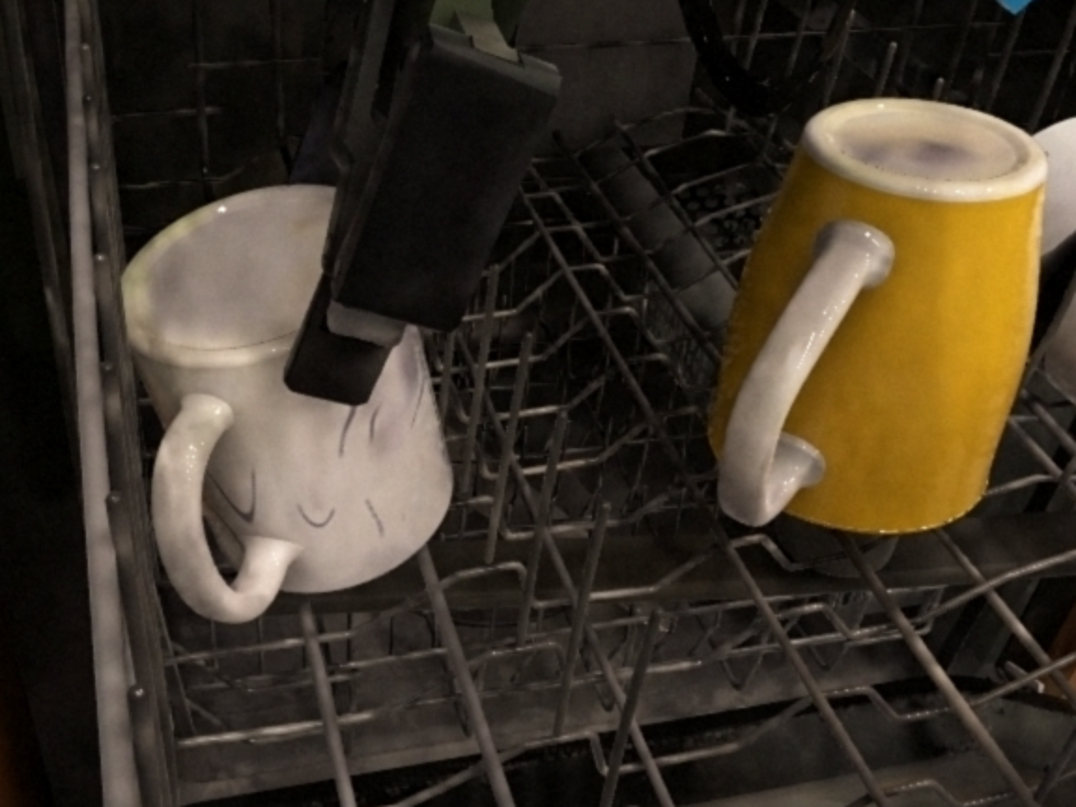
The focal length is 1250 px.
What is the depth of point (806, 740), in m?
0.766
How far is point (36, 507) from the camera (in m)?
0.587
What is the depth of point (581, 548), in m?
0.475
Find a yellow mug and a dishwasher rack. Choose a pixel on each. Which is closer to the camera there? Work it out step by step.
Yellow mug: at (923, 279), depth ≈ 32.8 cm
Dishwasher rack: at (632, 8), depth ≈ 59.0 cm
Depths: 32.8 < 59.0
Closer to the camera: yellow mug
